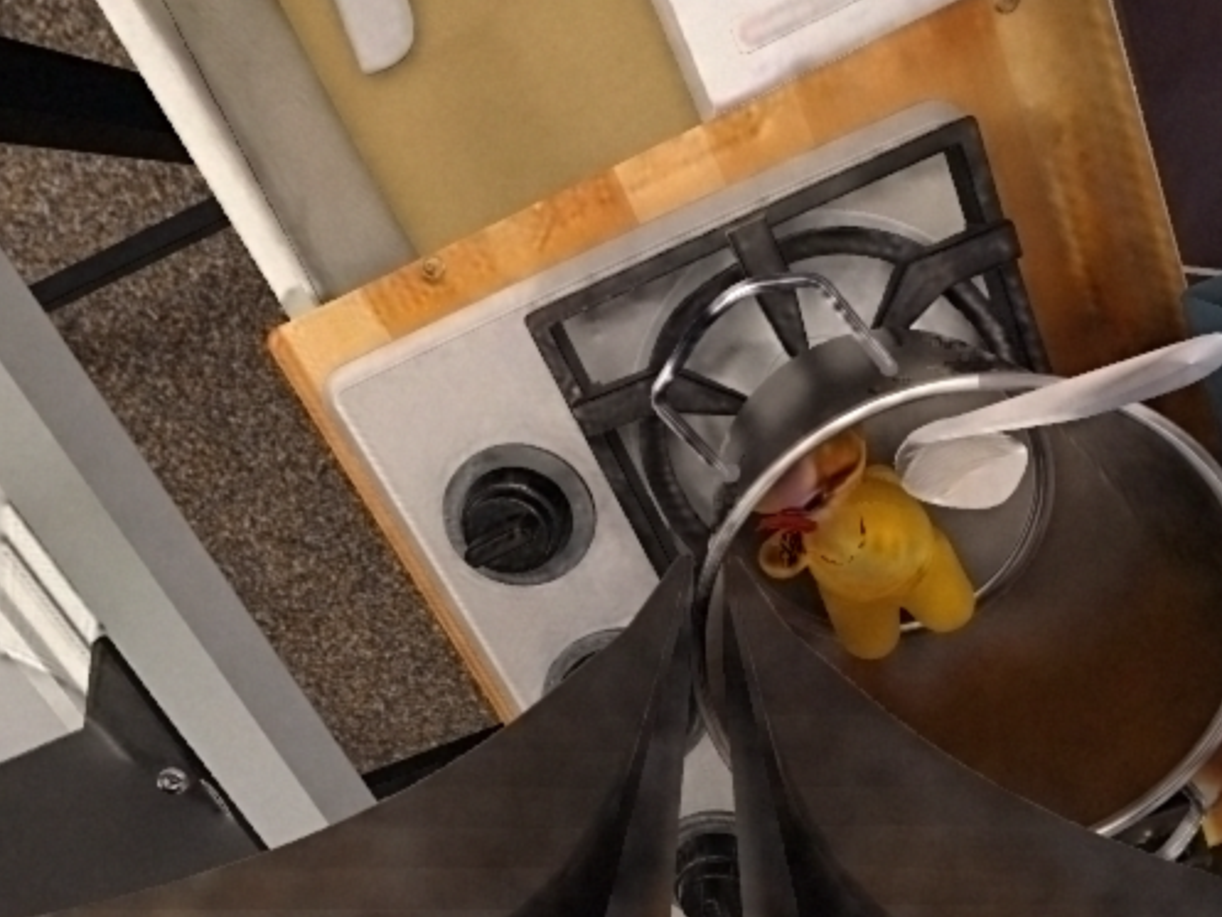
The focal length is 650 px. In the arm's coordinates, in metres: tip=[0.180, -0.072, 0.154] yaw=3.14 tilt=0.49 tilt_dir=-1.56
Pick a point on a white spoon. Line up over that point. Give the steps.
White spoon: at (938, 463)
Where the gripper would land: (709, 426)
Gap right in the picture ≈ 0.055 m
Gap up in the picture ≈ 0.007 m, ignoring height (the point only appears below the landing spot because of the viewpoint)
Picture right, in the arm's axes = (cos(yaw), sin(yaw)) = (cos(3.14), sin(3.14)) = (-1.000, 0.002)
Picture up, in the arm's axes = (-sin(yaw), cos(yaw)) = (-0.002, -1.000)
Move = gap right * picture right + gap up * picture up = 0.055 * (-1.000, 0.002) + 0.007 * (-0.002, -1.000) = (-0.055, -0.007) m
Goal = tip + move = (0.180, -0.072) + (-0.055, -0.007) = (0.125, -0.079) m
Distance to move = sqrt((-0.055)^2 + (-0.007)^2) = 0.055 m
Lined up before moving (within 0.02 m)? 0.055 >= 0.02, so no
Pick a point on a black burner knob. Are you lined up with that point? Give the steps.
Black burner knob: at (532, 517)
Where the gripper would land: (709, 426)
Gap right in the picture ≈ -0.053 m
Gap up in the picture ≈ -0.022 m
Picture right, in the arm's axes = (cos(yaw), sin(yaw)) = (cos(3.14), sin(3.14)) = (-1.000, 0.002)
Picture up, in the arm's axes = (-sin(yaw), cos(yaw)) = (-0.002, -1.000)
Move = gap right * picture right + gap up * picture up = -0.053 * (-1.000, 0.002) + (-0.022) * (-0.002, -1.000) = (0.053, 0.022) m
Goal = tip + move = (0.180, -0.072) + (0.053, 0.022) = (0.233, -0.050) m
Distance to move = sqrt(0.053^2 + 0.022^2) = 0.057 m
Lined up (within 0.02 m)? 0.057 >= 0.02, so no
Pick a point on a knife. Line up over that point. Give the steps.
Knife: at (370, 6)
Where the gripper would land: (709, 426)
Gap right in the picture ≈ -0.142 m
Gap up in the picture ≈ 0.151 m
Picture right, in the arm's axes = (cos(yaw), sin(yaw)) = (cos(3.14), sin(3.14)) = (-1.000, 0.002)
Picture up, in the arm's axes = (-sin(yaw), cos(yaw)) = (-0.002, -1.000)
Move = gap right * picture right + gap up * picture up = -0.142 * (-1.000, 0.002) + 0.151 * (-0.002, -1.000) = (0.142, -0.151) m
Goal = tip + move = (0.180, -0.072) + (0.142, -0.151) = (0.322, -0.223) m
Distance to move = sqrt(0.142^2 + (-0.151)^2) = 0.207 m
Lined up before moving (within 0.02 m)? 0.207 >= 0.02, so no
